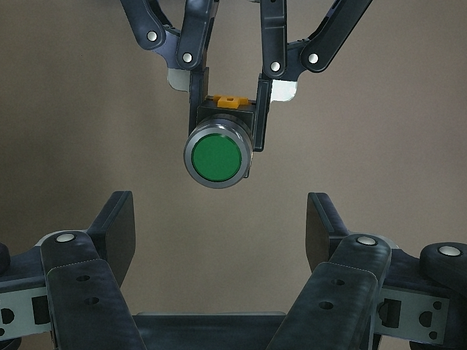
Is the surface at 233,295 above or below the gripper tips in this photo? Below
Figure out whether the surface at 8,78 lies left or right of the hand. Left
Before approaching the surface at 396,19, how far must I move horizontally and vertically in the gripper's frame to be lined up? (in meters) 0.161 meters to the right, 0.067 meters up
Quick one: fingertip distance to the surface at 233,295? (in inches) 7.2 inches
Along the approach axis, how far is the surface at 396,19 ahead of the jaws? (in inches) 12.8 inches
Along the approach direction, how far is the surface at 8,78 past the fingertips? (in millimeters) 276 millimeters
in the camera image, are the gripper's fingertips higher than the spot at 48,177 No
